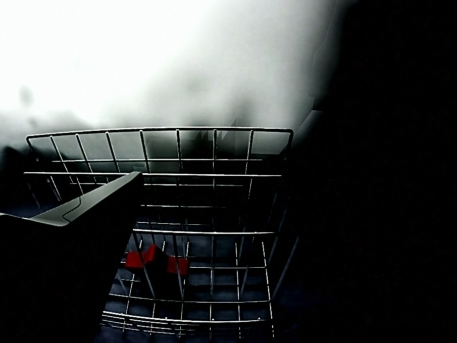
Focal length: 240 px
> how far till the fingertips are even with the spot at pixel (82, 193)
(Unit: cm) Format: JSON
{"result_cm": 6.3}
> How far is the spot at pixel (251, 314) in front of your fingers, counting only the direction they point? (Unit: cm) Format: JSON
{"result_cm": 3.6}
> how far left or right do the fingers have to go to be in line with the spot at pixel (118, 307)
(Unit: cm) Format: JSON Count right as positive.
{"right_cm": -11.2}
